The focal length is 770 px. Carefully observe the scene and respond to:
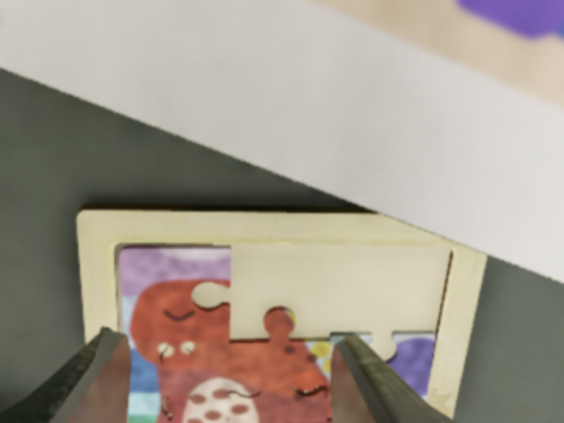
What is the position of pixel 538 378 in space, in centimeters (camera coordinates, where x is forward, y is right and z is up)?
(23.5, 7.7, -5.1)

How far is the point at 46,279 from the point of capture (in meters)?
0.207

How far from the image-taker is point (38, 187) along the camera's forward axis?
196 mm

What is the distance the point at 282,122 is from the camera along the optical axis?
0.135 m

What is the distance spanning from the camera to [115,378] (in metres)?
0.132

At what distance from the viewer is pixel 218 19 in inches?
4.97

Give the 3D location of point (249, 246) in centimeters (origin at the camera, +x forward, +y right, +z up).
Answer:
(20.5, -0.9, -1.0)

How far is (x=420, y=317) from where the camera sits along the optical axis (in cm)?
21.9

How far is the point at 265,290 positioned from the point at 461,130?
0.089 metres

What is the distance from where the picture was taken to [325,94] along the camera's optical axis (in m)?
0.133

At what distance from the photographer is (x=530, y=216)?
14.7 cm

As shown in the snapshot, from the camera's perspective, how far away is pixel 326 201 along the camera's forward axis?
205mm

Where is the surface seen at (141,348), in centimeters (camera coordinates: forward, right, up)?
(21.3, -4.0, -3.9)
